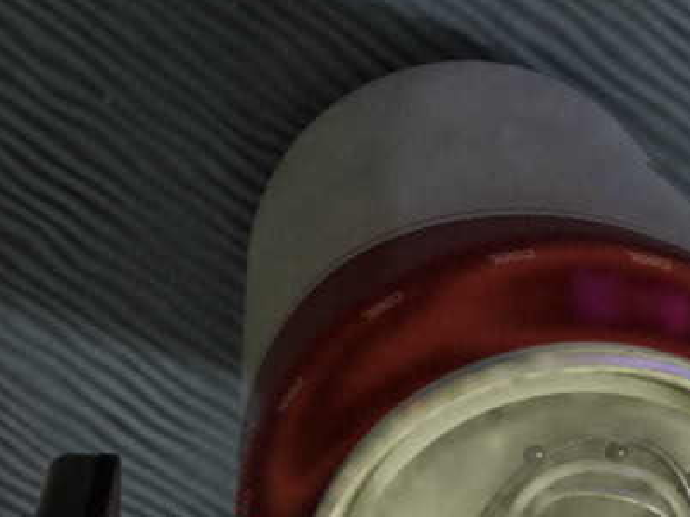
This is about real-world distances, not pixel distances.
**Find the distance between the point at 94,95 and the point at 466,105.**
I'd say 69 mm.

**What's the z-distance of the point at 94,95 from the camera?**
Roughly 262 mm.

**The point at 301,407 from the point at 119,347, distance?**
That's roughly 116 mm.

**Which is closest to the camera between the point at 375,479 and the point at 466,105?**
The point at 375,479 is nearer.

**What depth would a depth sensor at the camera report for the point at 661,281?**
Approximately 160 mm.

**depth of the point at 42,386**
I'd say 275 mm.

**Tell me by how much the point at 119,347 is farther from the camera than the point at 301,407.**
Roughly 111 mm farther from the camera.

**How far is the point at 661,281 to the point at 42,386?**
About 140 mm.

